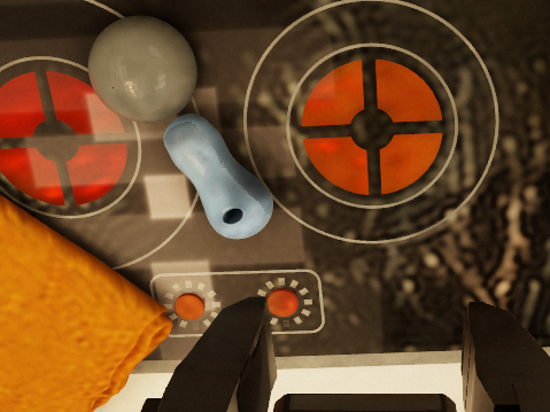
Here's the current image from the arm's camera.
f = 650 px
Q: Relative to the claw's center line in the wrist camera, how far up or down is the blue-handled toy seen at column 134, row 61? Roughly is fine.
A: 6 centimetres up
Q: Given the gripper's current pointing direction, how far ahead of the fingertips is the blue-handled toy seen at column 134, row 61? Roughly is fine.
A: 6 centimetres
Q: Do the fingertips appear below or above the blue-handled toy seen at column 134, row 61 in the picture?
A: below
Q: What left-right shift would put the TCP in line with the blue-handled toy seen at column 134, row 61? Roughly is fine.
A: 7 centimetres left
